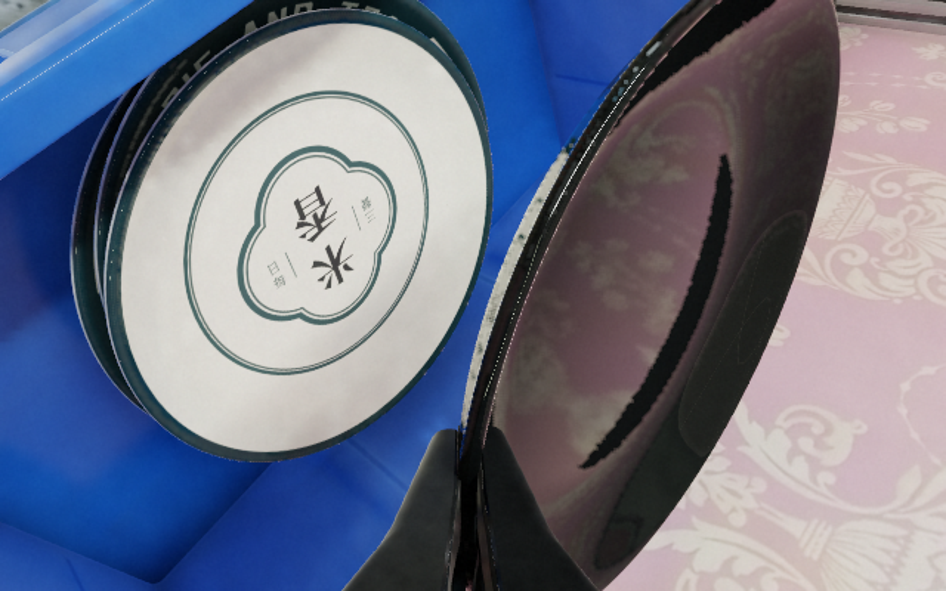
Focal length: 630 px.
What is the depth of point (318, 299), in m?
0.26
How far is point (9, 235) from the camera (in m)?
0.20
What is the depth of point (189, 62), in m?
0.19
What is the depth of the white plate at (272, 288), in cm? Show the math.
Actual size ≈ 17.3 cm
Edges: (192, 447), (404, 23)
Size in pixels = √((404 - 192)² + (447 - 23)²) = 474 px
Distance = focal length · actual size / size in pixels = 630 · 17.3 / 474 = 23.0 cm
